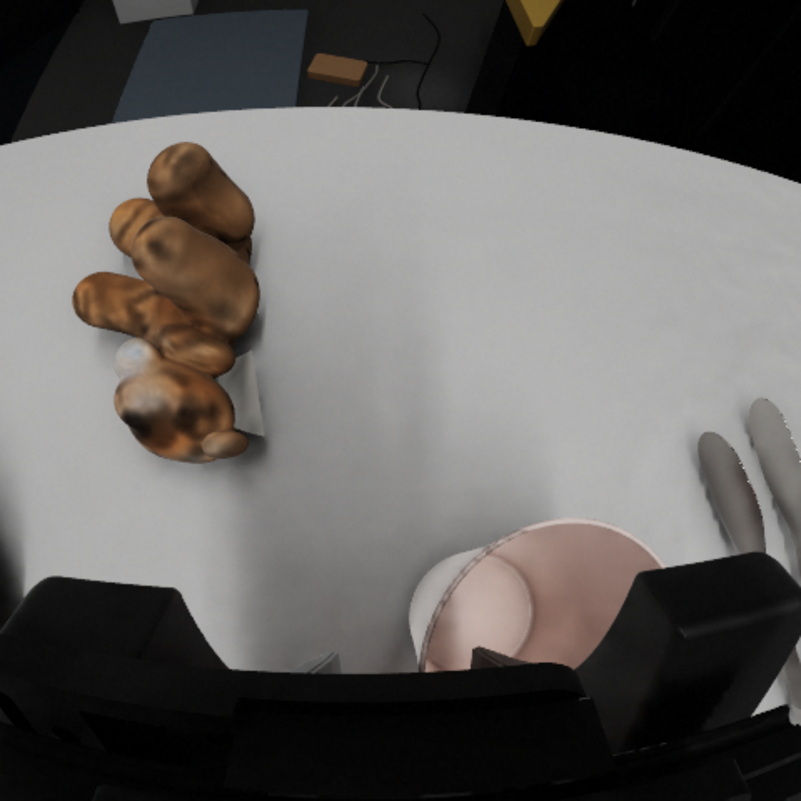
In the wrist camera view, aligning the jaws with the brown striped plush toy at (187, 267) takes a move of 0.079 m to the left and 0.108 m up.
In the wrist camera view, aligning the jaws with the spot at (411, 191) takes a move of 0.009 m to the right and 0.135 m up.
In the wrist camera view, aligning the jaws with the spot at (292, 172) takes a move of 0.061 m to the left and 0.148 m up.
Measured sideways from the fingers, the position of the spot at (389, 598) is 0.005 m to the left.
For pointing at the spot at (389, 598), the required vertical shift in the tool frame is down.
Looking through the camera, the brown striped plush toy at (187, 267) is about 0.180 m away.
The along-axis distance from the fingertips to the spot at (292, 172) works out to 0.207 m.
